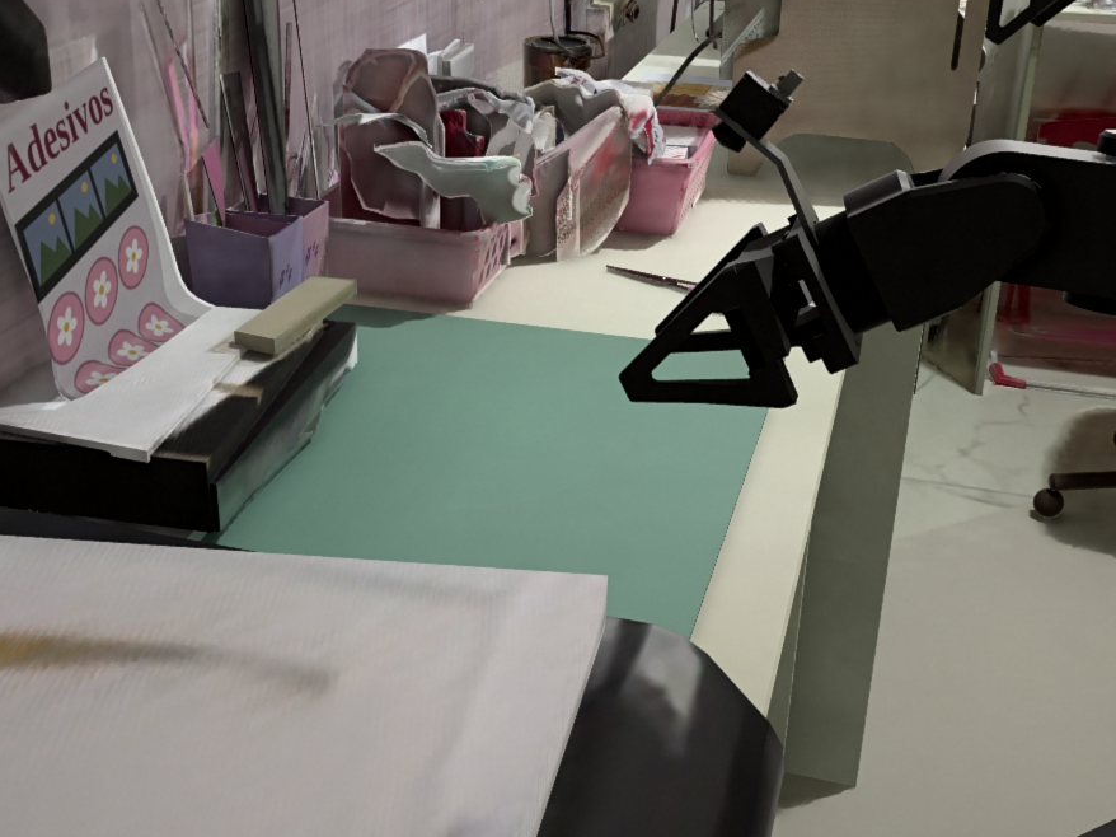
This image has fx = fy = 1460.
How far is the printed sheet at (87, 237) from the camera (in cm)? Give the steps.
Actual span ≈ 17.9 cm
Endpoints: (28, 104), (141, 359)
Span in pixels = √((141 − 28)² + (359 − 104)²) = 279 px
Distance from the camera = focal length × actual span ÷ span in pixels = 1460 × 17.9 ÷ 279 = 93.7 cm
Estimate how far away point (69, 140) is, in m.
0.939
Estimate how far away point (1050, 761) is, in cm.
185.7
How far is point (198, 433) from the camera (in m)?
0.879
